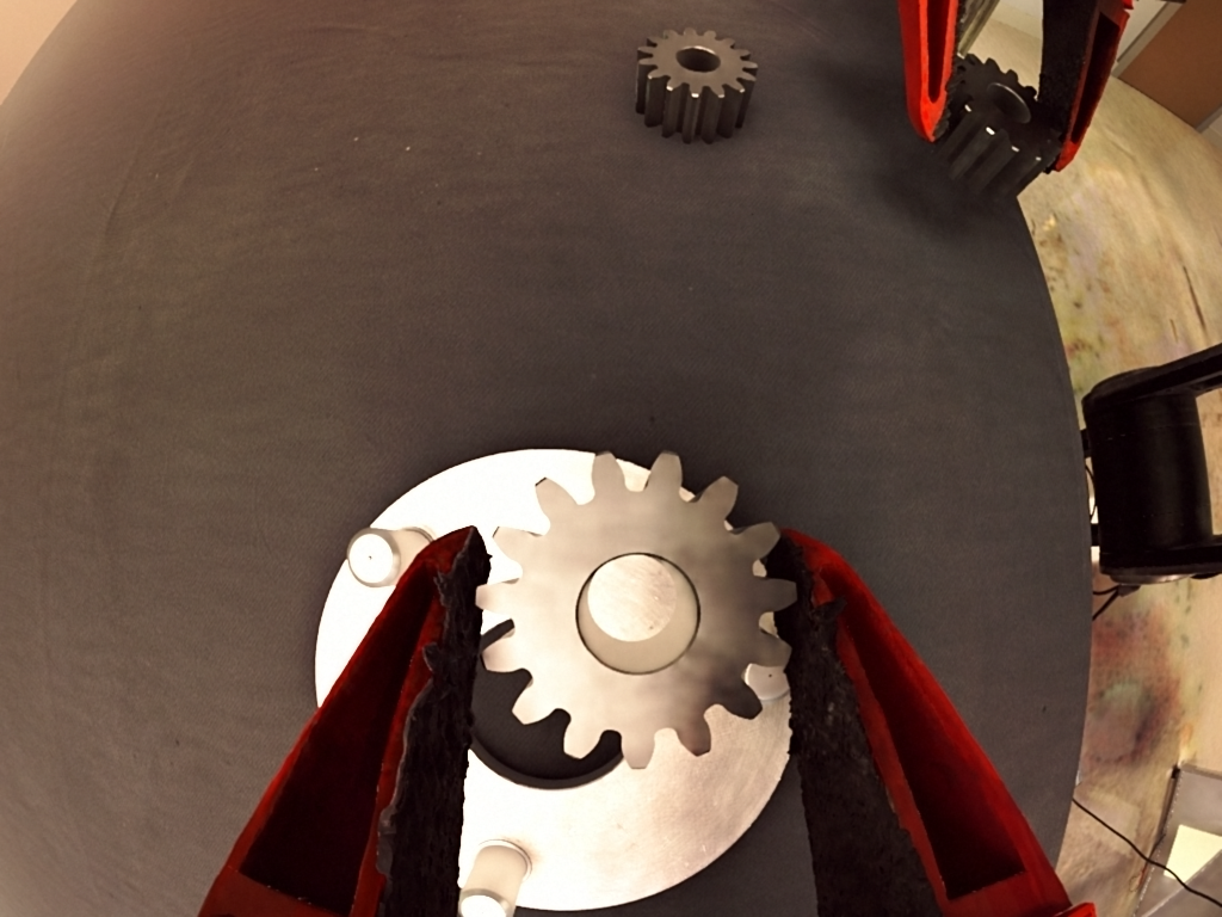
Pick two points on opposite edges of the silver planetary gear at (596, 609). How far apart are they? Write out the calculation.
Physical size ≈ 3.8 cm
Endpoints: (490, 612), (786, 606)
Size in the image = √((786 − 490)² + (612 − 606)²) = 296 px
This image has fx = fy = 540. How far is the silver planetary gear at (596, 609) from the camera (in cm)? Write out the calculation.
Depth = focal length × physical size ÷ size in the image = 540 × 3.8 ÷ 296 = 6.9 cm
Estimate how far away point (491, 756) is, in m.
0.135
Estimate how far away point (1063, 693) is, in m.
0.136
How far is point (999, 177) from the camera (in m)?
0.116
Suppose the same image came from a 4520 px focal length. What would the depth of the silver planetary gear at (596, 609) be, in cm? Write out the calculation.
Depth = focal length × physical size ÷ size in the image = 4520 × 3.8 ÷ 296 = 58.0 cm
